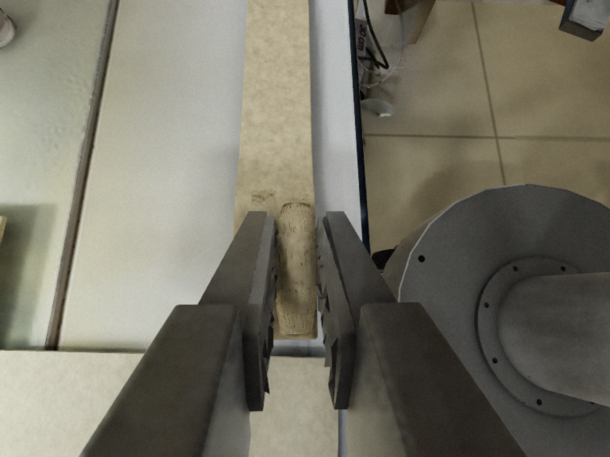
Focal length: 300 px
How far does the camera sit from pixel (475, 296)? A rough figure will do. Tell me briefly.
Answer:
Roughly 20 in from the viewpoint.
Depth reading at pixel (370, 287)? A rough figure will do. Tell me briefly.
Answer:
2 in from the camera.
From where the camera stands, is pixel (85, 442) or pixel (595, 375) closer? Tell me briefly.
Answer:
I'd say pixel (85, 442).
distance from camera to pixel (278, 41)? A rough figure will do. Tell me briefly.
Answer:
Approximately 4 in.
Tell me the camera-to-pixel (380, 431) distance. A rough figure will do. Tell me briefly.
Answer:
It's roughly 1 in from the lens.
